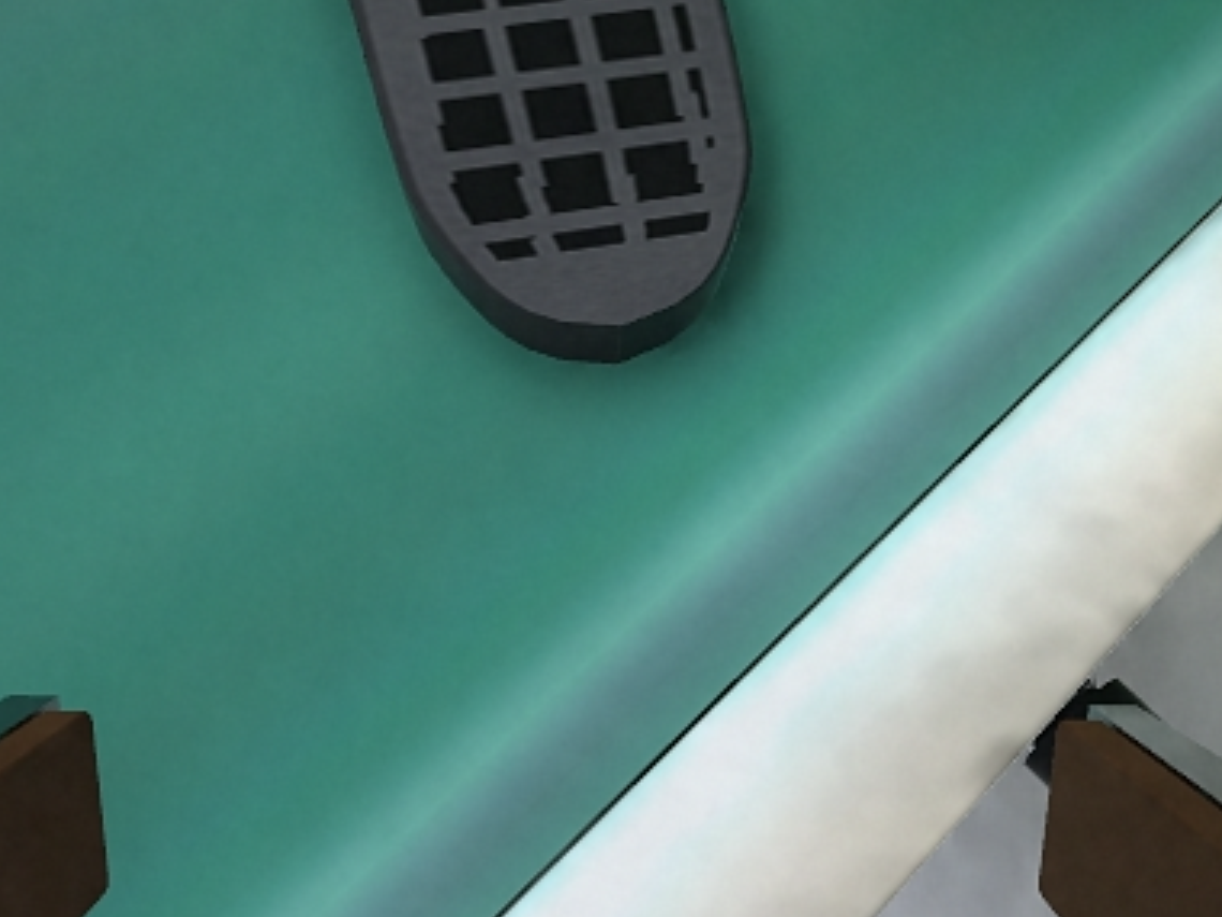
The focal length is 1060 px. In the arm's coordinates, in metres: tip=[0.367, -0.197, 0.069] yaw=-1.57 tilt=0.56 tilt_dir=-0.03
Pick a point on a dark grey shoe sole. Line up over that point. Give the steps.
Dark grey shoe sole: at (625, 88)
Where the gripper would land: (574, 861)
Gap right in the image ≈ 0.006 m
Gap up in the image ≈ 0.119 m
Image right, in the arm's axes = (cos(yaw), sin(yaw)) = (cos(-1.57), sin(-1.57)) = (0.001, -1.000)
Image up, in the arm's axes = (-sin(yaw), cos(yaw)) = (1.000, 0.001)
Move = gap right * image right + gap up * image up = 0.006 * (0.001, -1.000) + 0.119 * (1.000, 0.001) = (0.119, -0.006) m
Goal = tip + move = (0.367, -0.197) + (0.119, -0.006) = (0.486, -0.203) m
Length of the move = sqrt(0.119^2 + (-0.006)^2) = 0.119 m
Lined up before moving (within 0.02 m)? 0.119 >= 0.02, so no
